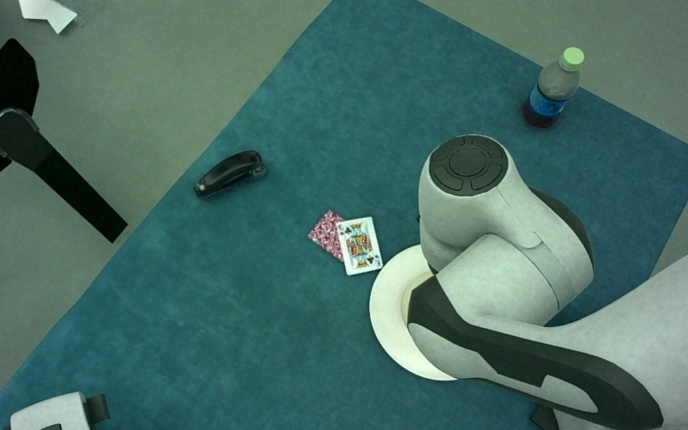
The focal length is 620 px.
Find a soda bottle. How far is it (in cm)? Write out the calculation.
Location: (551, 93)
Opposite edges: (536, 83), (567, 101)
Size in the image = √((567 − 536)² + (101 − 83)²) = 36 px
True size ≈ 5.5 cm
Distance = focal length × true size ÷ size in the image = 620 × 5.5 ÷ 36 = 94.7 cm
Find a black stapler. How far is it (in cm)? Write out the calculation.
Location: (213, 181)
Opposite edges: (193, 188), (261, 159)
Size in the image = √((261 − 193)² + (188 − 159)²) = 74 px
True size ≈ 11.4 cm
Distance = focal length × true size ÷ size in the image = 620 × 11.4 ÷ 74 = 95.5 cm
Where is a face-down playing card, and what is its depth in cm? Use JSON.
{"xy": [324, 228], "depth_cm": 95.7}
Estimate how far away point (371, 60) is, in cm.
107.7
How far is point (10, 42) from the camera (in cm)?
143.5
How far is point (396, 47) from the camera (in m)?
1.089
